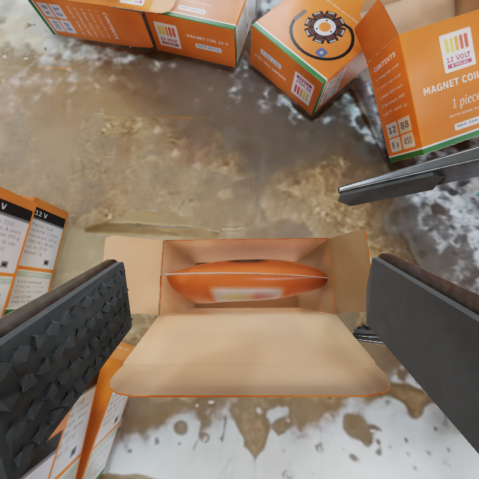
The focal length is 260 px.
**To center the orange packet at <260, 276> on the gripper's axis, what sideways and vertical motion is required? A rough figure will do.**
1 centimetre to the right, 2 centimetres down.

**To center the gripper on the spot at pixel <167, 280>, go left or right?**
Left.

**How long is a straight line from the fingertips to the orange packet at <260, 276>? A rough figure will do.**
~8 centimetres.

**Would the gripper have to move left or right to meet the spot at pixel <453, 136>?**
Right.

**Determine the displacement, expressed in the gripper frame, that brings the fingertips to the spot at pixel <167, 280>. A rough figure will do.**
Move 5 centimetres to the left, 3 centimetres down and 7 centimetres forward.

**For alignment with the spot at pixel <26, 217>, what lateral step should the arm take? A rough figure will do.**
19 centimetres to the left.

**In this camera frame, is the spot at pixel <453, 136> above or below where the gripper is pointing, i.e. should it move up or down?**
Up.

